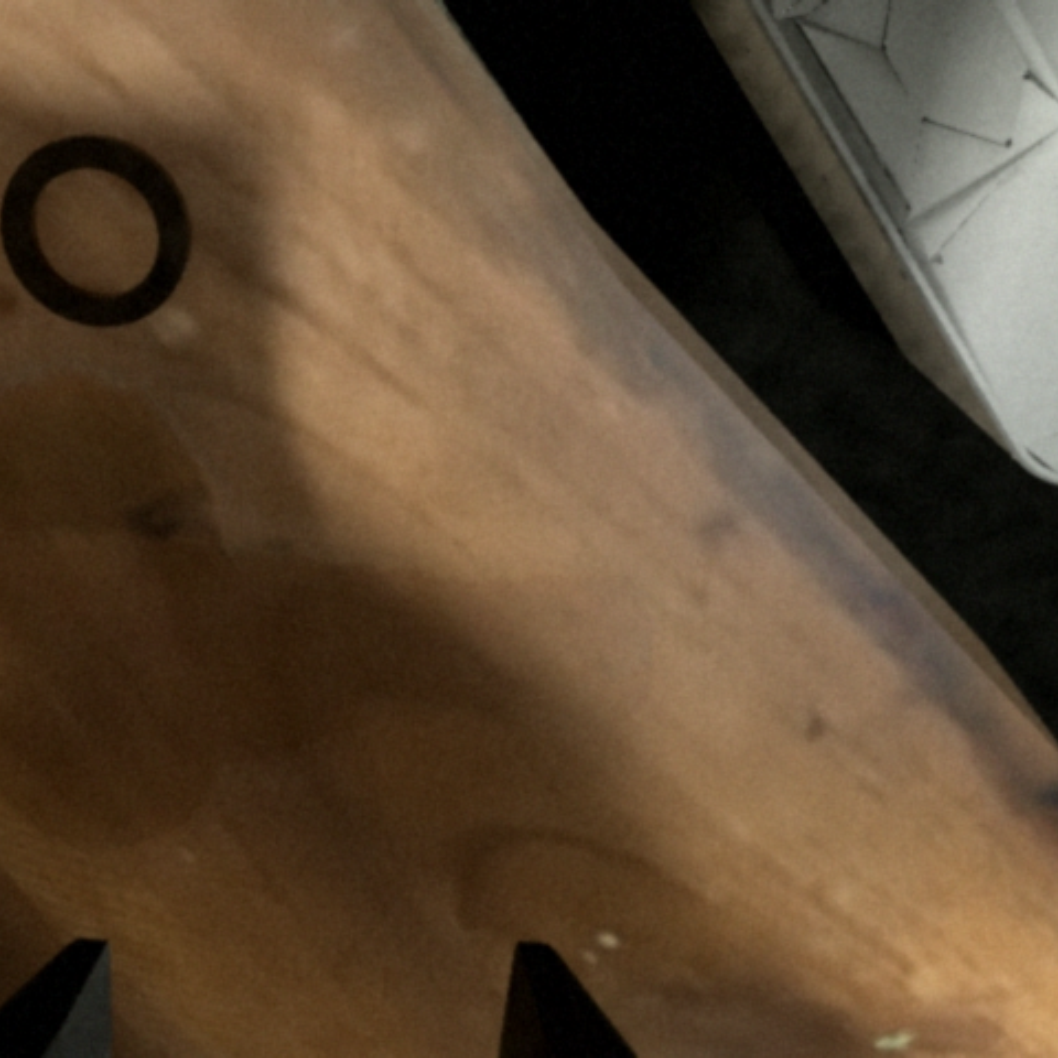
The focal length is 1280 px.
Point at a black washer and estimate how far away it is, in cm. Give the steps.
Pixel: (113, 314)
Edges: (51, 141), (140, 319)
Span in the image = sqrt((140 - 51)**2 + (319 - 141)**2) = 199 px
Physical span ~ 2.0 cm
Depth = focal length * physical span / span in the image = 1280 * 2.0 / 199 = 12.9 cm
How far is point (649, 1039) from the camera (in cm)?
17.9
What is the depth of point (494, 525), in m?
0.147
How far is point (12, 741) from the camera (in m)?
0.163
